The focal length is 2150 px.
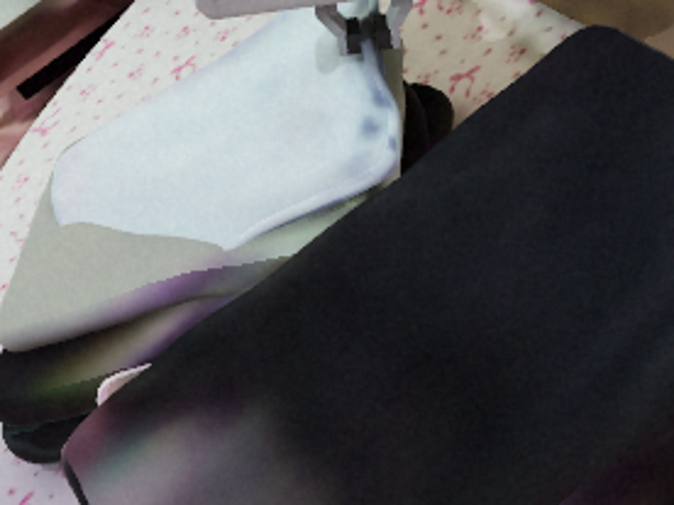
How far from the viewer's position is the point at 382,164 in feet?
4.191

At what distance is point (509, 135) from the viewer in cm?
98.3

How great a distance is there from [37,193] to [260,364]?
73.7cm

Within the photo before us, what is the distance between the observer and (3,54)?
1.795 meters

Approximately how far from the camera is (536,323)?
35.25 inches

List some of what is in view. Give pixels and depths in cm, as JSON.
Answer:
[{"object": "folded light blue shirt", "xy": [284, 164], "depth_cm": 132.3}, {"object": "folded black sweater", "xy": [289, 484], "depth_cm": 88.3}]

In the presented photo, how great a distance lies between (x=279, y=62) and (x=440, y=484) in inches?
23.33

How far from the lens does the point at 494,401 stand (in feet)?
2.867

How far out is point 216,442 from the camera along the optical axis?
91.2 centimetres

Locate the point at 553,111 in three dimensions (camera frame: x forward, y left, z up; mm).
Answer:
(983, -99, 65)

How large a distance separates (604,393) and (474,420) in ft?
0.175

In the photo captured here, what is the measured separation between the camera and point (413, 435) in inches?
34.34

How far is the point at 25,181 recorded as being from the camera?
1.654m

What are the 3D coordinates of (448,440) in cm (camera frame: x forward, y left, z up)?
(86.5, -4.5, -7.6)
